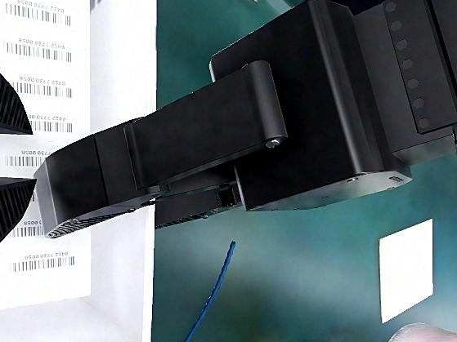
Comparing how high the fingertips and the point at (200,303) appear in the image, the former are higher.
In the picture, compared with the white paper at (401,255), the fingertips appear higher.
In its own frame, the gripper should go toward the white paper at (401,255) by 27.6 centimeters right and 10.6 centimeters down.
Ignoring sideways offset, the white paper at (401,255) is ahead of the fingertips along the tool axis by 32.2 centimeters.
